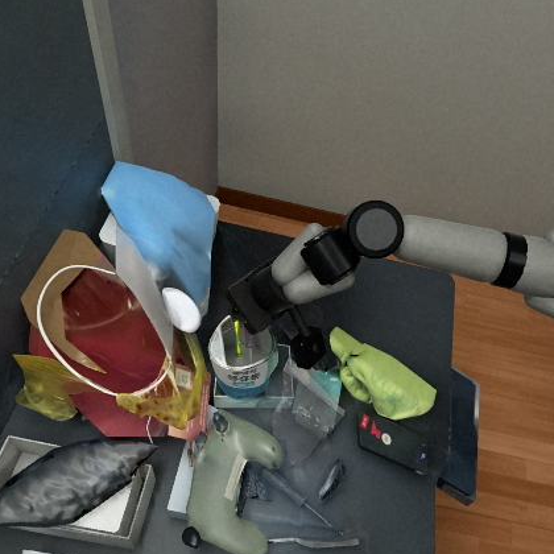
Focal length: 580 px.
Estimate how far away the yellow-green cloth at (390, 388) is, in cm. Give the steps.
True span ~ 18.5 cm
Endpoints: (331, 346), (424, 412)
Span in the image = sqrt((424 - 331)**2 + (412 - 346)**2) = 114 px
Distance from the camera = focal length * true span / span in the image = 580 * 18.5 / 114 = 94.1 cm
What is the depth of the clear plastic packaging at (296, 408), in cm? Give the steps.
True span ~ 9.8 cm
Endpoints: (273, 429), (321, 387)
Span in the image = sqrt((321 - 273)**2 + (429 - 387)**2) = 64 px
Distance from the camera = focal length * true span / span in the image = 580 * 9.8 / 64 = 88.8 cm
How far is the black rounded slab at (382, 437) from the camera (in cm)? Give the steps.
True span ~ 11.9 cm
Endpoints: (356, 426), (427, 457)
Span in the image = sqrt((427 - 356)**2 + (457 - 426)**2) = 77 px
Distance from the camera = focal length * true span / span in the image = 580 * 11.9 / 77 = 89.6 cm
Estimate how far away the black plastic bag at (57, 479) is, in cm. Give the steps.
True span ~ 9.4 cm
Endpoints: (42, 456), (82, 516)
Span in the image = sqrt((82 - 42)**2 + (516 - 456)**2) = 72 px
Distance from the camera = focal length * true span / span in the image = 580 * 9.4 / 72 = 75.7 cm
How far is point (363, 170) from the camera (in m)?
1.899
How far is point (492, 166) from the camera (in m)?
1.801
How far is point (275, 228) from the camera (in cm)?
209.7
